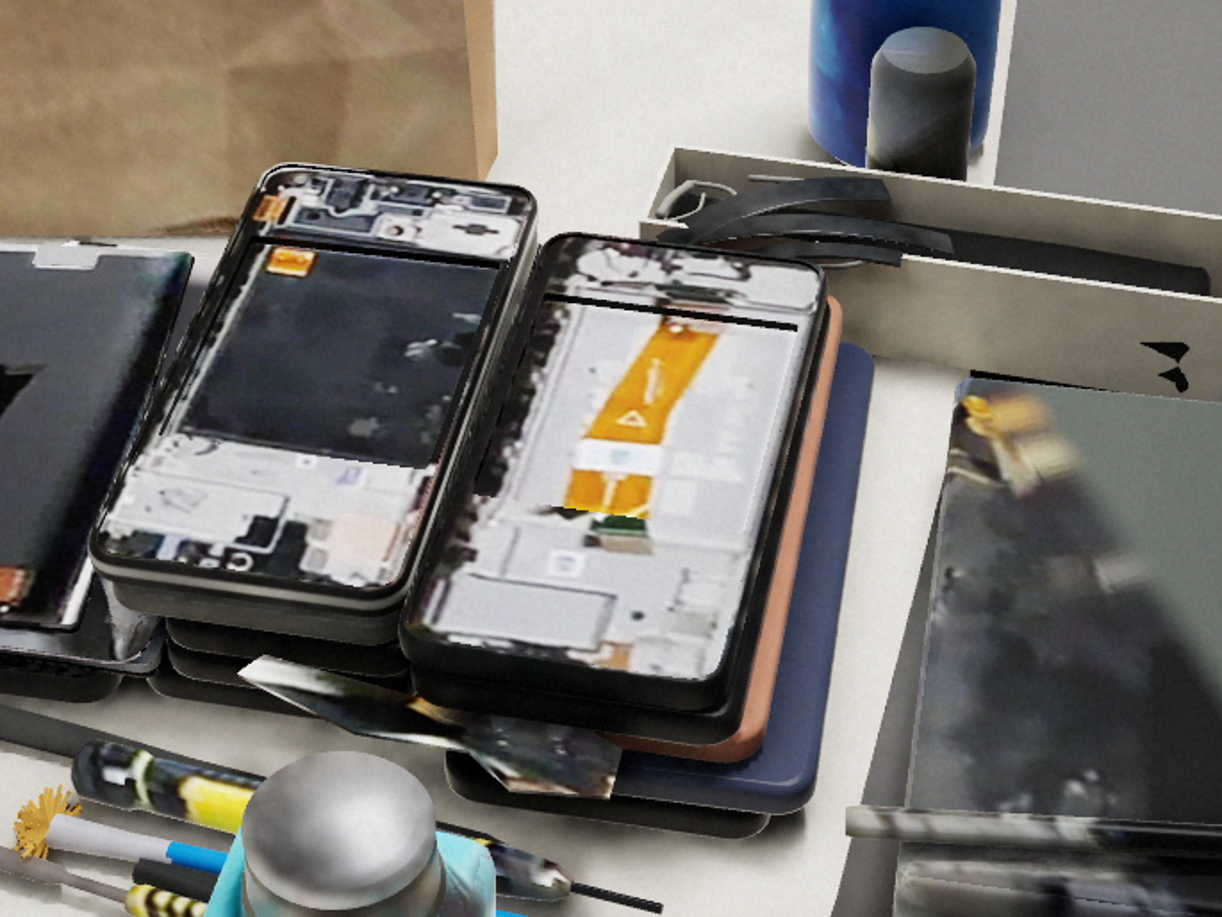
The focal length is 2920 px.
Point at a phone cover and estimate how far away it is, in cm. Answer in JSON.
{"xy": [123, 630], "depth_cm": 68.0}
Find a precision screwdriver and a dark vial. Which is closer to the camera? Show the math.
Precision screwdriver: pixel (102, 776), depth ≈ 65.0 cm
Dark vial: pixel (914, 109), depth ≈ 76.1 cm
Comparison: 65.0 < 76.1
Closer to the camera: precision screwdriver
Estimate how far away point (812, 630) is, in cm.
66.2
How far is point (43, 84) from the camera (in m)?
0.807
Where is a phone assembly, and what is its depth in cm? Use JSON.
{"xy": [305, 471], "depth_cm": 67.9}
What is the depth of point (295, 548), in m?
0.659
